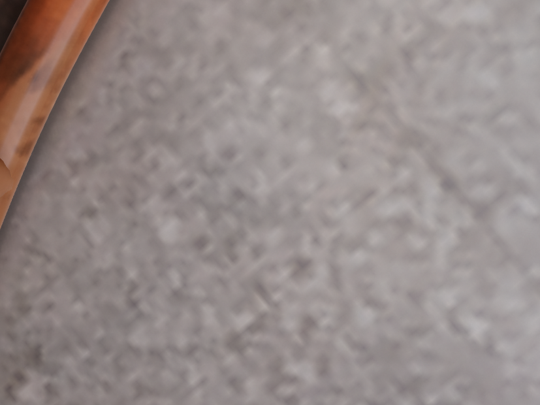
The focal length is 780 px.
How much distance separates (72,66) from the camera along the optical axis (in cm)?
46.0

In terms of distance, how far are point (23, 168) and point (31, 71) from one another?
6.0 cm

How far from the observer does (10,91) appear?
44.1 cm

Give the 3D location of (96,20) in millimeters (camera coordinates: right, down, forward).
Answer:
(-101, -106, 455)

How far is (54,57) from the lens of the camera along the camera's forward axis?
1.453 ft

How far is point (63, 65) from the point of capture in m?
0.449

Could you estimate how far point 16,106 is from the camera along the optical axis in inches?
17.44

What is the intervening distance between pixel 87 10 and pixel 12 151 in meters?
0.091

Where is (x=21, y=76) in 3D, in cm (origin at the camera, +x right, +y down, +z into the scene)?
(-13.9, -7.1, 44.0)

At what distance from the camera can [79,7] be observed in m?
0.439

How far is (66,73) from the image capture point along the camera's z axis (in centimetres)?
45.6

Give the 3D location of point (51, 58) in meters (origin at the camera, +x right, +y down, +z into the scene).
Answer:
(-0.123, -0.081, 0.442)

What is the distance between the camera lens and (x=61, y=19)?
43.7 centimetres

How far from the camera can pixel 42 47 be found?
43.8 centimetres
